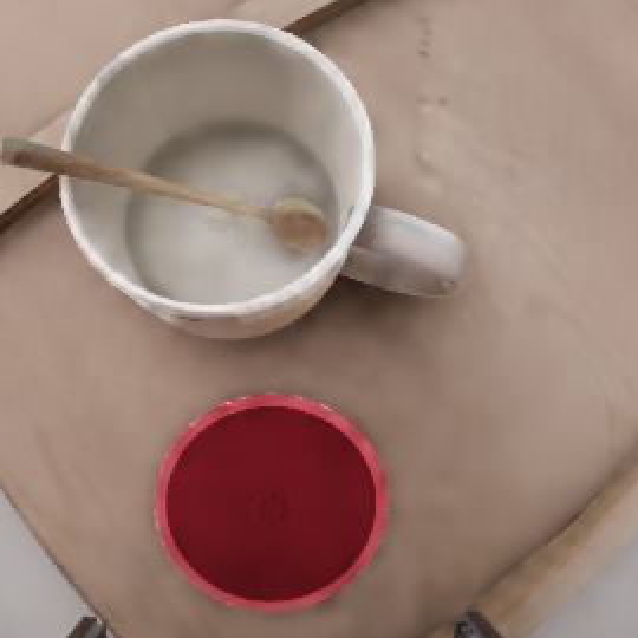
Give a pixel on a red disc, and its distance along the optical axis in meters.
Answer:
(294, 478), 0.198 meters

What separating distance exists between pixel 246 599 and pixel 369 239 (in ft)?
0.498

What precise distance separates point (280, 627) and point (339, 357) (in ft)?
0.387

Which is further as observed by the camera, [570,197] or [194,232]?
[570,197]

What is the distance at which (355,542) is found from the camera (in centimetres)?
19.9

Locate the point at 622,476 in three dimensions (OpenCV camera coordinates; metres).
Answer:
(0.141, 0.074, 0.210)

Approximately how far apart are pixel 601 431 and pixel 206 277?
0.187m

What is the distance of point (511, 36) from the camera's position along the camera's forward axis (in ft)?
0.733

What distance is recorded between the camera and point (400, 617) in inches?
7.95

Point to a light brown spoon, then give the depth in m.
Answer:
(291, 220), 0.188 m

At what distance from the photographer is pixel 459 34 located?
22.0cm

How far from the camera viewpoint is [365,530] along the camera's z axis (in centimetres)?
20.0

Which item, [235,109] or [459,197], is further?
[459,197]

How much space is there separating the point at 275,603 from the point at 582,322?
0.177 metres

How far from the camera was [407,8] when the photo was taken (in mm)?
218

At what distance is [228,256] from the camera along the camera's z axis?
19.8 cm

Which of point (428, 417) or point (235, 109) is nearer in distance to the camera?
point (235, 109)

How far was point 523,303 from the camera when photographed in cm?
21.5

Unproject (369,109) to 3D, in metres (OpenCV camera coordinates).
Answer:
(0.023, -0.089, 0.213)
